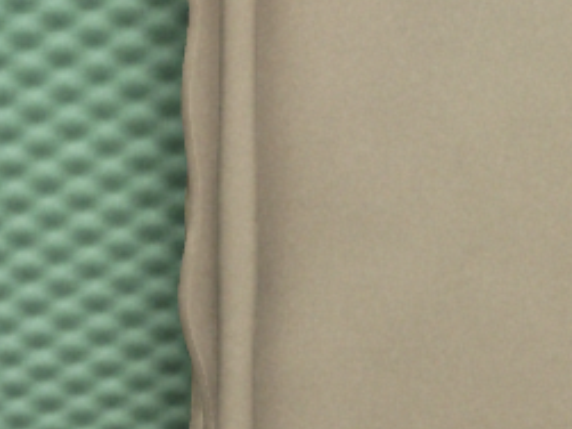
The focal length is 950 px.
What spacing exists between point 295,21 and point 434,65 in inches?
0.93

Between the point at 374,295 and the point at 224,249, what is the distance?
0.027 m

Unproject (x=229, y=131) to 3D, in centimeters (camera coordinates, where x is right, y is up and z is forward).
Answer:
(-0.9, 1.3, 15.0)

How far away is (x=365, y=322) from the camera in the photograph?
0.529 feet

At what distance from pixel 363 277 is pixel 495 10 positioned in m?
0.048

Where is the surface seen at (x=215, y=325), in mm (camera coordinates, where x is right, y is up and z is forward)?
(-12, -19, 160)

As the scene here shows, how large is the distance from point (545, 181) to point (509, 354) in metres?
0.029

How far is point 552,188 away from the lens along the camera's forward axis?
159mm

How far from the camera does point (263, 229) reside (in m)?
0.158

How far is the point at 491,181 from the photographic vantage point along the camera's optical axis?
0.519 ft

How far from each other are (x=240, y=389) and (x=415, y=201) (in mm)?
42

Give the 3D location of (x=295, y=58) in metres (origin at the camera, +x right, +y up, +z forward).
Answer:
(0.001, 0.025, 0.154)

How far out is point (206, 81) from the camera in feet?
0.504

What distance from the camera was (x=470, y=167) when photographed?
0.158 metres

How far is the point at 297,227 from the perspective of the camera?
159 millimetres

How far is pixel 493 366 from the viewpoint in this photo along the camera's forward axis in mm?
162

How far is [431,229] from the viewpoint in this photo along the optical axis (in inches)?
6.27

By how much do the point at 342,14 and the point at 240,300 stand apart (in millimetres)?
49
